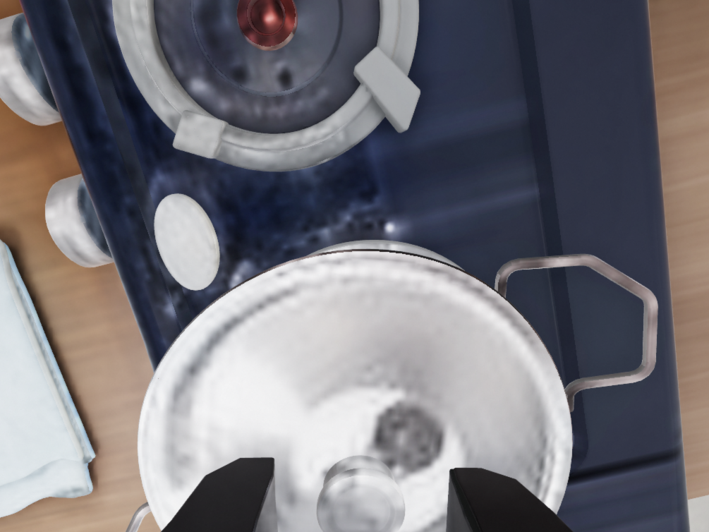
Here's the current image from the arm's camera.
Prompt: how far to the silver pot at (612, 276) from the fingertips
Answer in centimetres. Round it. Just the number.
Response: 7

Prompt: how far sideways is point (577, 5) from the tool tip
Answer in centimetres. Round it.
Response: 6 right

Prompt: Along the tool's pointing axis, how far past the tip is point (70, 82) (centimetres)? Round it. Just the number.
Response: 5

Prompt: How far ahead of the fingertips, along the approach axis, is point (577, 5) (centimetres)? Round it. Just the number.
Response: 5

